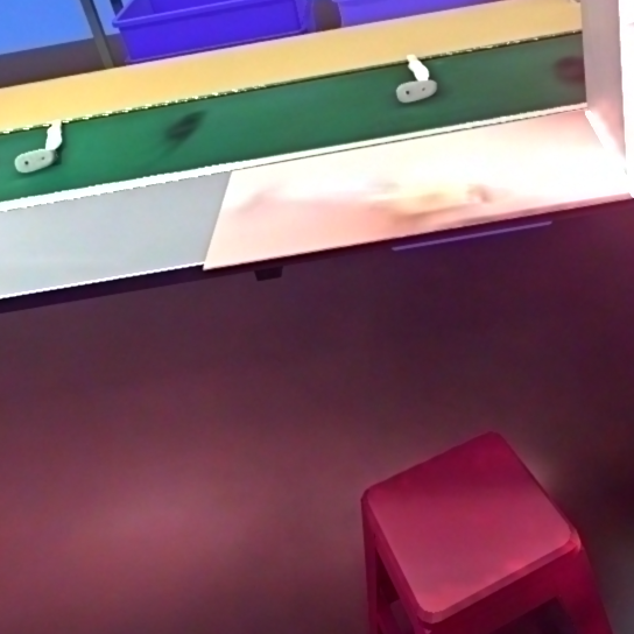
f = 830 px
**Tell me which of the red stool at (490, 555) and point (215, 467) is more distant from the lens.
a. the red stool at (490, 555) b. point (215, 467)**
b

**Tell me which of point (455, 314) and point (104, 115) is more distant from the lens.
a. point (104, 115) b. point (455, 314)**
b

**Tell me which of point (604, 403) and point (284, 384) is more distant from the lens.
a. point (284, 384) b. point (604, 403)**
a

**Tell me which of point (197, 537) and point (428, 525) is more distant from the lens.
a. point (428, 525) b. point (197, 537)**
b

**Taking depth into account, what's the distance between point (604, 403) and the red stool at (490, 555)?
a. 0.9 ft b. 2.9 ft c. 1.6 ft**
b

